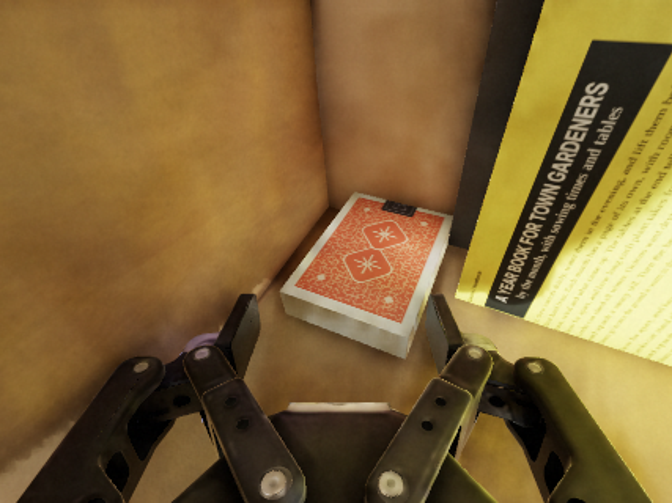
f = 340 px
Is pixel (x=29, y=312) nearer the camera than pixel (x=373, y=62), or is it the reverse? pixel (x=29, y=312)
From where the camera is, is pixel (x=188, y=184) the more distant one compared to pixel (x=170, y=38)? yes
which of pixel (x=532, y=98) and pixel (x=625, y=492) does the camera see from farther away pixel (x=532, y=98)
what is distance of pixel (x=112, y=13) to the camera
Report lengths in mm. 89mm
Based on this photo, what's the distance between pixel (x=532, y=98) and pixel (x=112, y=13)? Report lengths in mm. 123mm
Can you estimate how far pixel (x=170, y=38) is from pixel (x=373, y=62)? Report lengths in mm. 93mm
